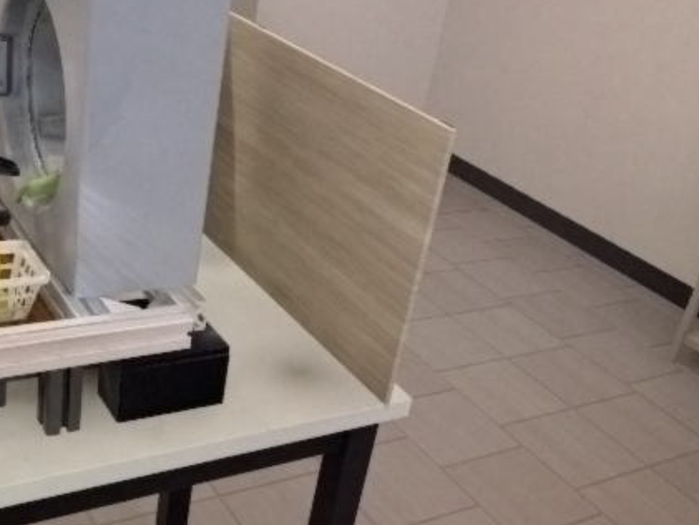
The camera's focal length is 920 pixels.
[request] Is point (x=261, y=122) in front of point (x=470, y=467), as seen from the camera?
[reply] Yep.
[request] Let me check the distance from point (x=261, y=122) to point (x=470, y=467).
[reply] The vector from point (x=261, y=122) to point (x=470, y=467) has a length of 138 cm.
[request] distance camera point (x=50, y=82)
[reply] In camera coordinates, point (x=50, y=82) has a depth of 122 cm.
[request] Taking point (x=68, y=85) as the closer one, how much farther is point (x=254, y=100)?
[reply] Subtracting the depth of point (x=68, y=85) from that of point (x=254, y=100) gives 43 cm.
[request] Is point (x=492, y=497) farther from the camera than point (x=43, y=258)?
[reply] Yep.
